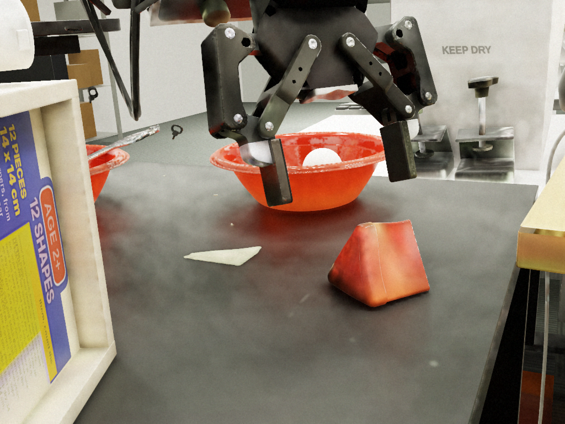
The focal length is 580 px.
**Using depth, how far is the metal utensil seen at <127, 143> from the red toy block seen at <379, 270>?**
27.5 centimeters

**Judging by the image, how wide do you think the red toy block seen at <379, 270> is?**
5.8 centimeters

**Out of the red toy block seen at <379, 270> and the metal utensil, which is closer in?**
The red toy block

